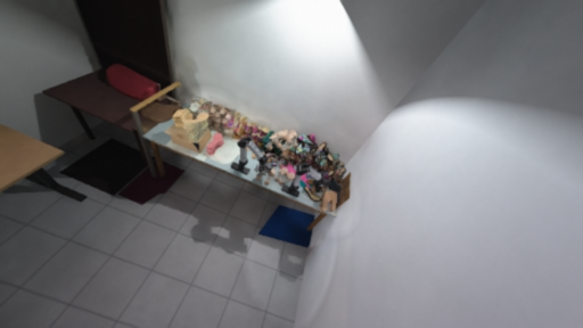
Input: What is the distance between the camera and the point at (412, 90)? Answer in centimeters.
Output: Roughly 167 cm.
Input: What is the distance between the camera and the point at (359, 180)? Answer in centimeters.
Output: Roughly 195 cm.
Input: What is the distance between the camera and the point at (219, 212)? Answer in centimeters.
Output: Roughly 251 cm.
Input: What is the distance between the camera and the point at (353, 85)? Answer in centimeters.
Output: Roughly 181 cm.
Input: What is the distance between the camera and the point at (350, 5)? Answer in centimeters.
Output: Roughly 143 cm.
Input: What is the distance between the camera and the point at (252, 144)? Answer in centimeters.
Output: Roughly 176 cm.
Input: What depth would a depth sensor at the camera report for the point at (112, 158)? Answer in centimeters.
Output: Roughly 248 cm.
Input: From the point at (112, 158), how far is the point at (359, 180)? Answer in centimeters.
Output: Roughly 297 cm.
